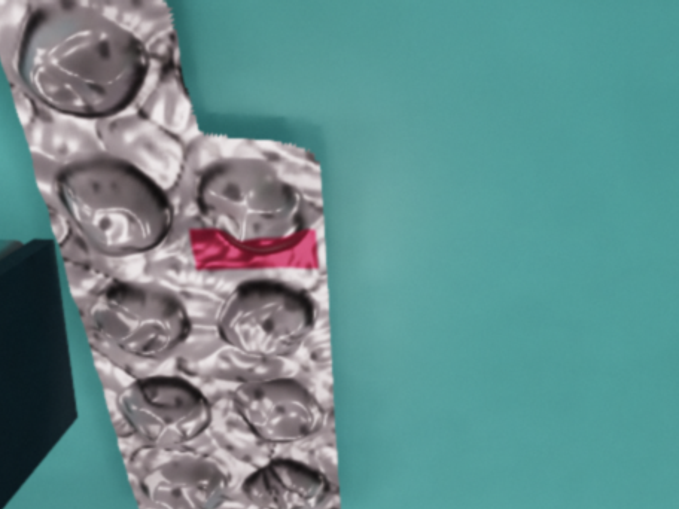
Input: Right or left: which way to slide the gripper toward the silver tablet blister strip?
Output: Left
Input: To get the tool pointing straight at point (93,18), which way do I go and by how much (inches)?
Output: 1.4 inches left / 1.3 inches up
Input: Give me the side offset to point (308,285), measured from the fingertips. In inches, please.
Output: 0.6 inches left
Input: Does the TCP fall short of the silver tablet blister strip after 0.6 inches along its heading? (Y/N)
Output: Y
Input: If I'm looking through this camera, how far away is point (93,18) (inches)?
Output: 3.9 inches
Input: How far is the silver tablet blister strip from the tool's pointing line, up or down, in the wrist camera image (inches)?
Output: 0.6 inches up
